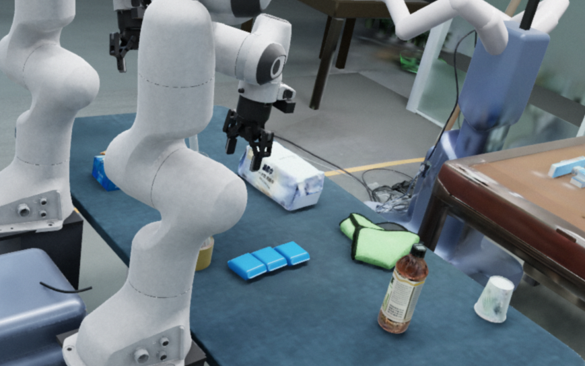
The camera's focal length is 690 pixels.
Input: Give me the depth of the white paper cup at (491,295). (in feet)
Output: around 4.9 feet
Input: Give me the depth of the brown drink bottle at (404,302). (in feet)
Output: around 4.5 feet
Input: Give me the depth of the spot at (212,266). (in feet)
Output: around 4.9 feet
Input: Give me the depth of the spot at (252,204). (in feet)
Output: around 5.8 feet
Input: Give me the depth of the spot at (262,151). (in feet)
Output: around 4.9 feet
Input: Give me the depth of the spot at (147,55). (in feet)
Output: around 3.1 feet
